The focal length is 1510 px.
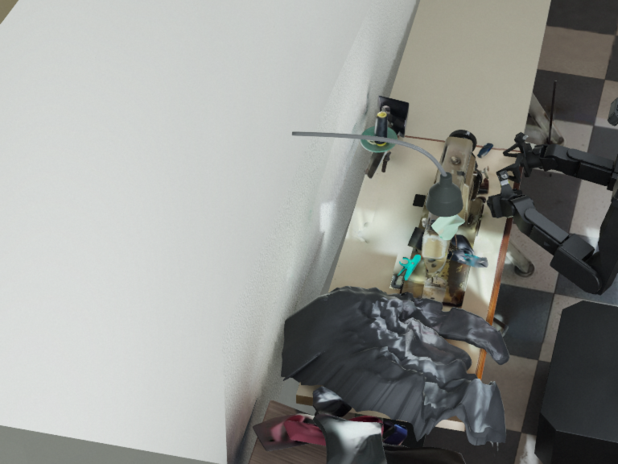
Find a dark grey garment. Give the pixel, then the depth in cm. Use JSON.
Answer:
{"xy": [422, 379], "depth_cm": 409.7}

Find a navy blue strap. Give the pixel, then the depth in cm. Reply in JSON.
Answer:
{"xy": [401, 437], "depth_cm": 405.5}

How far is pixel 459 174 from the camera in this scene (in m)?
4.536

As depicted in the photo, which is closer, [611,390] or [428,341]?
[428,341]

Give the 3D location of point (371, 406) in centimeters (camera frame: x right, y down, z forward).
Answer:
(17.0, 47.5, 410.7)

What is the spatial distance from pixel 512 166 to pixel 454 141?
24.2 centimetres

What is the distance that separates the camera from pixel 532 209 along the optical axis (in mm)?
4518

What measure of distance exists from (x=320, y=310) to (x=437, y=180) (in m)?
0.563

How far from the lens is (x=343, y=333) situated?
4.234 m

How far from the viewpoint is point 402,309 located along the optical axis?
4.340 meters

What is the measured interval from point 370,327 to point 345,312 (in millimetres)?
85

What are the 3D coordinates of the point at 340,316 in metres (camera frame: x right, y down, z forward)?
(0.090, 0.238, 4.273)

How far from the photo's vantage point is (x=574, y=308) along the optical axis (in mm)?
5211

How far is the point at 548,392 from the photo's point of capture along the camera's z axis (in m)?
4.928

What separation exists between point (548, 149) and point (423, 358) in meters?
0.953

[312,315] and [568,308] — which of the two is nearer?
[312,315]

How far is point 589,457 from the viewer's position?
4.852 m

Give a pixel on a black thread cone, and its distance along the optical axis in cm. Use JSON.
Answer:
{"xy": [383, 131], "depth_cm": 482.5}

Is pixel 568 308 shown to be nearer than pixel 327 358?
No

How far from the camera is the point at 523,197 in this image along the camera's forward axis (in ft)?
14.956
